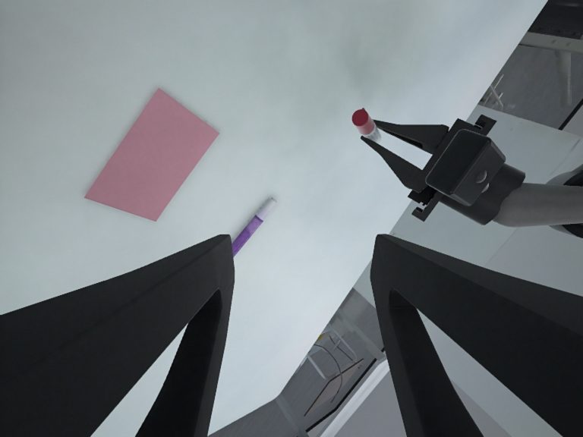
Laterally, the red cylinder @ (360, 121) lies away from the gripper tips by 5.4 cm right.
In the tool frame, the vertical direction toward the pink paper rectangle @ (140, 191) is down.
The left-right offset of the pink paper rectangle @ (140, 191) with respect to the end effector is 15.9 cm left.
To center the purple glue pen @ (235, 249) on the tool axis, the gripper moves 8.4 cm left and 19.2 cm down.
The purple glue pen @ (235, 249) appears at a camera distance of 41.9 cm.
